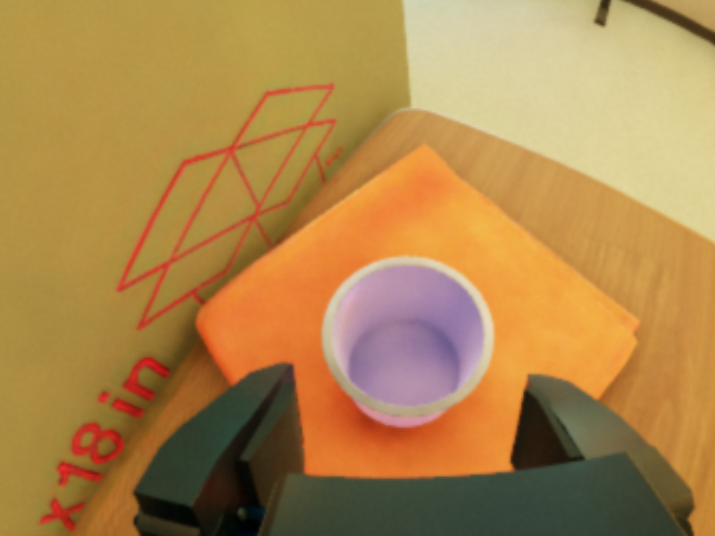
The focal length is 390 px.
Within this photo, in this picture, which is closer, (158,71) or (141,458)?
(158,71)

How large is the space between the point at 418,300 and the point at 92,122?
12.6 centimetres

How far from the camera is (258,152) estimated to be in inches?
6.52

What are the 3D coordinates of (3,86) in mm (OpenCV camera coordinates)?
(-95, -45, 66)

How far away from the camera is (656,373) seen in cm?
14.2

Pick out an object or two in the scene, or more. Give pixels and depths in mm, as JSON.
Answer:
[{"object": "cup", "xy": [394, 317], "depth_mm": 156}]

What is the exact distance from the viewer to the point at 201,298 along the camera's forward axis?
0.559 ft

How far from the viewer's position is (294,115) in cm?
17.5

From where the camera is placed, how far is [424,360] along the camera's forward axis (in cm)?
14.8

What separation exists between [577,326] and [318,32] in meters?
0.18

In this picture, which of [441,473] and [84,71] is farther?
[441,473]

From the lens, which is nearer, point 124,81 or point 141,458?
point 124,81

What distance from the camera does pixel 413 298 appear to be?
0.462 feet

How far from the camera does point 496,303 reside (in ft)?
0.52

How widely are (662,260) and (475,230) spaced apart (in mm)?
112

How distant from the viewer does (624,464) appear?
21 millimetres

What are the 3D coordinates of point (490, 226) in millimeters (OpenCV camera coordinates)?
(63, -20, 179)

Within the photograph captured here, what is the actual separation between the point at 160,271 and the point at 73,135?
6.6 centimetres
